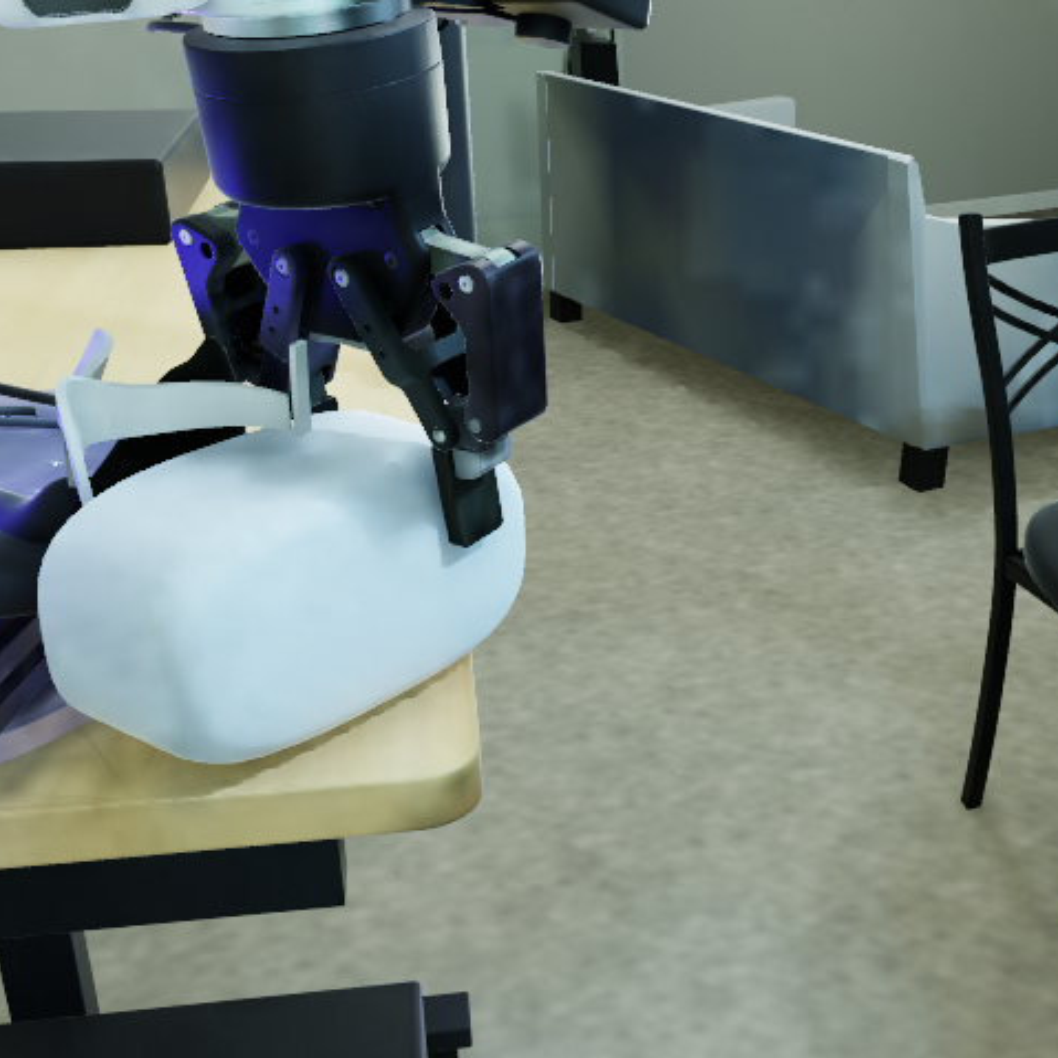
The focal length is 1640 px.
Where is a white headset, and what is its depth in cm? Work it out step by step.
Position in the image: (272, 544)
Edge pixels: (57, 382), (407, 688)
Span in the image = √((407 - 57)² + (688 - 382)²) = 465 px
Actual span ≈ 14.7 cm
Depth = focal length · actual span / span in the image = 1640 · 14.7 / 465 = 51.8 cm
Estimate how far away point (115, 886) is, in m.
0.55
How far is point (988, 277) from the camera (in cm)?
224.6
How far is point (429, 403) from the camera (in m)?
0.53
